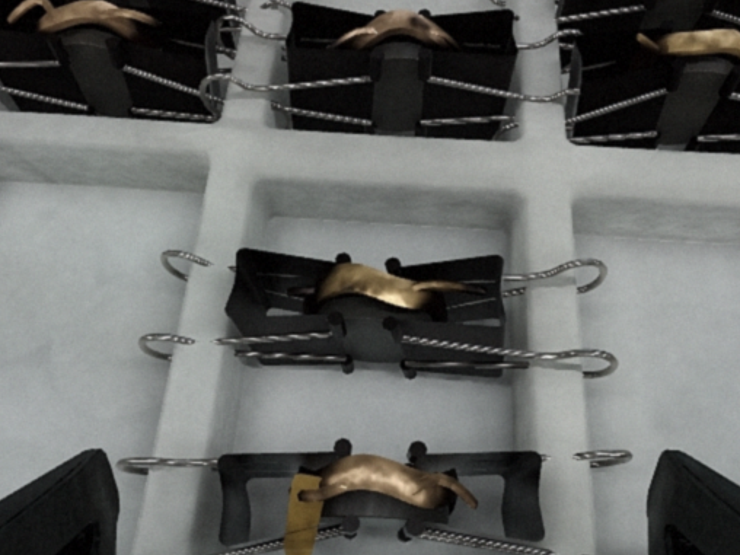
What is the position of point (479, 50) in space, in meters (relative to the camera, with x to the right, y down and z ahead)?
(0.039, -0.081, 0.219)

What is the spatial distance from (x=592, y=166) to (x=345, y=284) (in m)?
0.096

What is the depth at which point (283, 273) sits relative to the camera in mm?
177

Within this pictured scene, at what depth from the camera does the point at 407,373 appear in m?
0.186

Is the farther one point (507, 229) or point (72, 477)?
point (507, 229)

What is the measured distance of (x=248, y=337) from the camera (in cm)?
17.1

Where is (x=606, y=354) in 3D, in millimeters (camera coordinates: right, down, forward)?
(62, 20, 154)

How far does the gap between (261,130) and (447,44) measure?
68 millimetres

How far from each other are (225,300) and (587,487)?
0.373 feet

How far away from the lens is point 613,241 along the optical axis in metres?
0.212

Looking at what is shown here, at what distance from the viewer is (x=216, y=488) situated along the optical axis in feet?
0.550

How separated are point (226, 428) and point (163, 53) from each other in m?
0.125

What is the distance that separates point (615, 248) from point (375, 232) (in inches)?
3.36

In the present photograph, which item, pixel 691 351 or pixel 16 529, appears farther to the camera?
pixel 691 351

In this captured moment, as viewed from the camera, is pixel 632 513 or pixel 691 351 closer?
pixel 632 513

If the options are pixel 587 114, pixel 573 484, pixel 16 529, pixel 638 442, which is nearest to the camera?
pixel 16 529

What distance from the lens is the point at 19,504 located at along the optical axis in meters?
0.082

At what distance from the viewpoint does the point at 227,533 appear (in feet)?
0.464

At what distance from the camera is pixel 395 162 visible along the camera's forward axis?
199 millimetres

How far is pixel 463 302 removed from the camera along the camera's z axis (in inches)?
7.27

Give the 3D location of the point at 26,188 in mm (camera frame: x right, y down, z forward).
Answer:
(-127, -33, 227)

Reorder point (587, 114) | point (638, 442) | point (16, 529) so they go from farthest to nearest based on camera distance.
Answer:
1. point (587, 114)
2. point (638, 442)
3. point (16, 529)

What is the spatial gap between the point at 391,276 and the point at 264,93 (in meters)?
0.094
